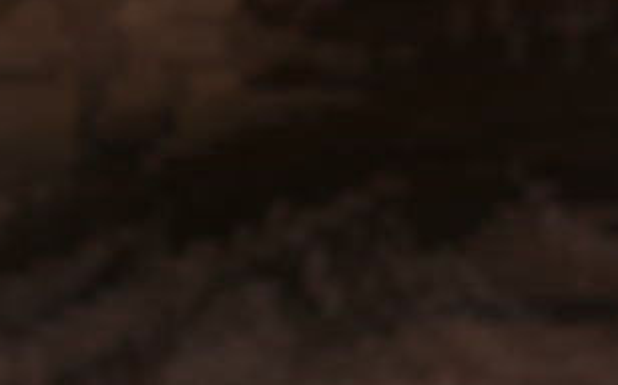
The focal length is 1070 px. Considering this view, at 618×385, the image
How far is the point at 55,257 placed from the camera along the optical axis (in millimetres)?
70

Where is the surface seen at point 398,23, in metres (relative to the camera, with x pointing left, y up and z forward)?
(-0.005, 0.010, 0.065)

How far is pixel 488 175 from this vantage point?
7.0cm

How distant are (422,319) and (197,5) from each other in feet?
0.10

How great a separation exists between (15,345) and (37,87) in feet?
0.06

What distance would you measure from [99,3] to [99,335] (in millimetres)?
23

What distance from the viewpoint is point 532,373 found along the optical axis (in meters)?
0.08

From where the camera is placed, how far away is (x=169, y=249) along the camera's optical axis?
0.232 feet

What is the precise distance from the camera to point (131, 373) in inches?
3.03

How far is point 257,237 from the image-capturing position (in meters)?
0.07

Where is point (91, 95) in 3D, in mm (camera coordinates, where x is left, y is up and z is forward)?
(14, 6, 66)

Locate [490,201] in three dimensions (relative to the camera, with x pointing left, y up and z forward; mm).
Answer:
(-12, -1, 71)

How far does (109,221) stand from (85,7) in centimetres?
1.4

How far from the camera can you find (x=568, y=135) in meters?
0.07

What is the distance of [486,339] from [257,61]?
2.9 cm

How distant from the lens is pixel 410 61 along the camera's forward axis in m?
0.07

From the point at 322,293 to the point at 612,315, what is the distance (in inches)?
0.85

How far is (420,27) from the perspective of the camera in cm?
6.5
